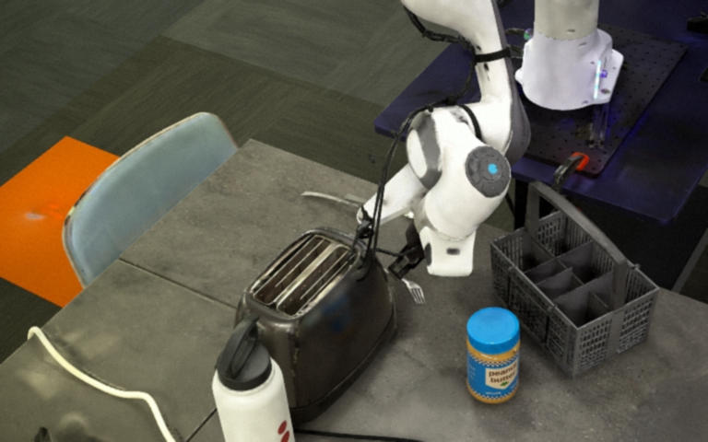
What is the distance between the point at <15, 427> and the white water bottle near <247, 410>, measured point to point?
approx. 46 centimeters

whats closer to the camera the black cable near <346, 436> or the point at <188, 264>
the black cable near <346, 436>

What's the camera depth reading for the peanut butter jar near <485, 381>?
approx. 154 centimeters

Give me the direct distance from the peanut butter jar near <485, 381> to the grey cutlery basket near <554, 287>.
approx. 19 centimeters

